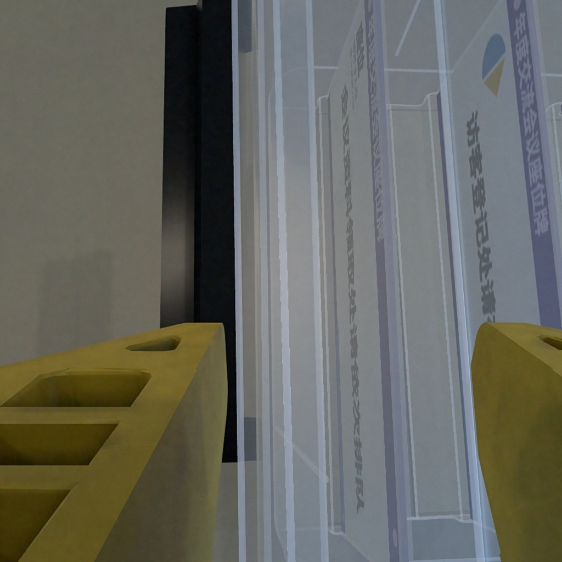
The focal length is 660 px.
**How far into the scene is the point at (x=213, y=17), counting from the camera?
[A] 102 millimeters [B] 185 millimeters [C] 337 millimeters [D] 56 millimeters**
[B]

**Hey, which is nearer the camera, the point at (x=171, y=32) or the point at (x=201, y=310)?
[A] the point at (x=171, y=32) [B] the point at (x=201, y=310)**
[B]

**Distance from camera to the point at (x=9, y=386): does it exceed 100 millimeters?
[A] No [B] Yes**
[A]

**What depth would a depth sensor at the camera report for the point at (x=10, y=406)?
[A] 35 millimeters [B] 58 millimeters**
[B]

**How much distance separates the camera from the point at (x=177, y=367)?
[A] 67 millimeters [B] 145 millimeters [C] 31 millimeters**
[A]

**The point at (x=201, y=310) and the point at (x=9, y=386): distance?
[A] 108 millimeters [B] 192 millimeters**
[A]

**Please estimate how far the point at (x=171, y=32) lies from the point at (x=10, y=406).
[A] 160 millimeters [B] 295 millimeters**
[A]

**How far does the point at (x=195, y=549) lie from the point of view of this shot?
[A] 68 millimeters [B] 139 millimeters [C] 33 millimeters [D] 16 millimeters**
[A]

